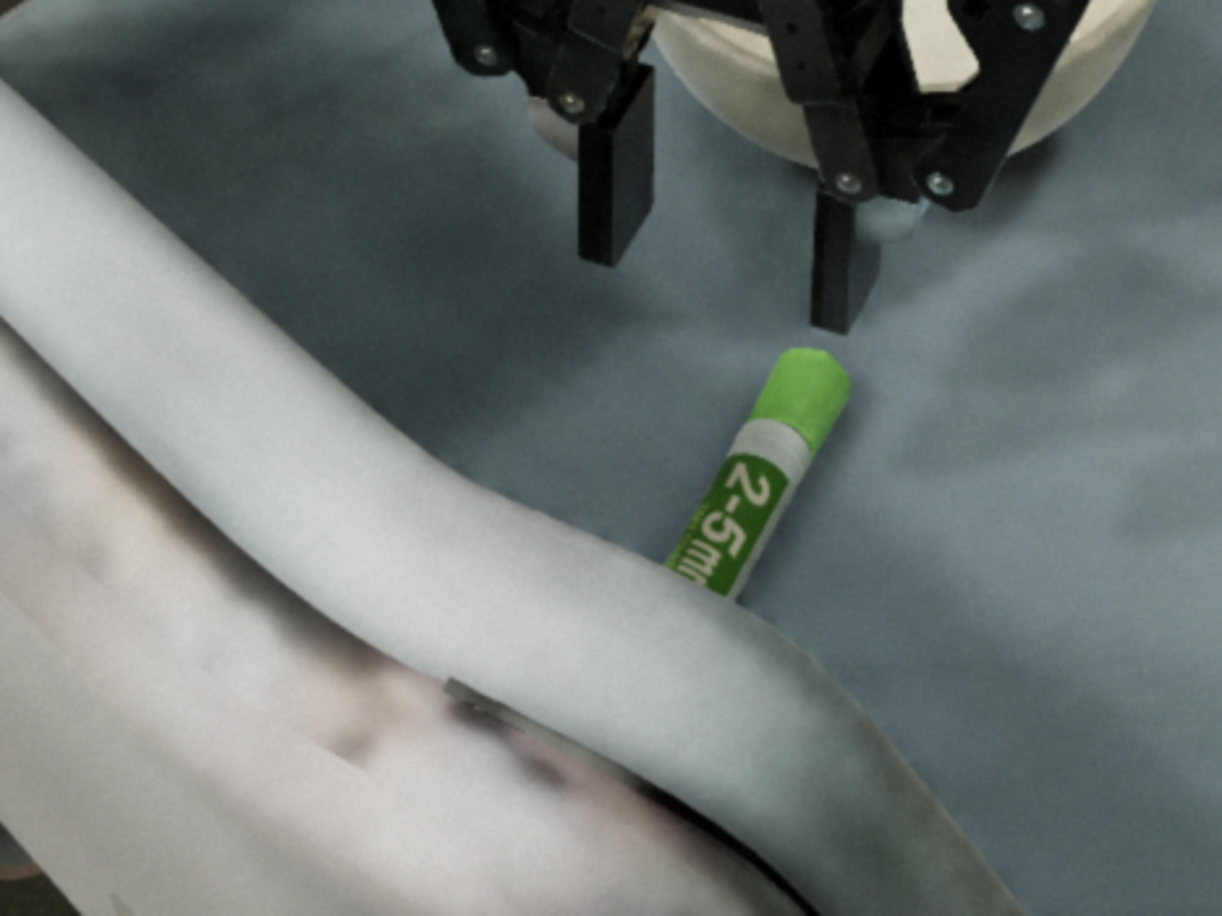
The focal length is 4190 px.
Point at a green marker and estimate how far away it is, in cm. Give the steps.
Location: (760, 472)
Edge pixels: (709, 486), (776, 524)
Apparent size = √((776 − 709)² + (524 − 486)²) = 77 px
True size ≈ 1.7 cm
Distance = focal length × true size / apparent size = 4190 × 1.7 / 77 = 92.5 cm
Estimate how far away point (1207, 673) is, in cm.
86.9
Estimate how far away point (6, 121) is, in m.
0.54
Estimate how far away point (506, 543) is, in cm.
49.7
